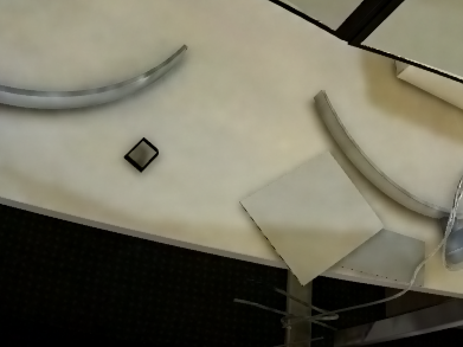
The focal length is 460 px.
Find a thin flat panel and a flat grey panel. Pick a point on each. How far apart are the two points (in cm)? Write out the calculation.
Thin flat panel: pixel (326, 219), depth ≈ 52.5 cm
Flat grey panel: pixel (392, 263), depth ≈ 54.7 cm
Gap across the image ≈ 10.6 cm
Depth gap = 54.7 - 52.5 = 2.2 cm
Straight-line distance = sqrt(gap across the image^2 + depth gap^2) = sqrt(10.6^2 + 2.2^2) = 10.8 cm
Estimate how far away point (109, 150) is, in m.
0.447
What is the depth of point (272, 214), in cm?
49.7
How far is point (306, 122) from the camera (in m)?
0.580
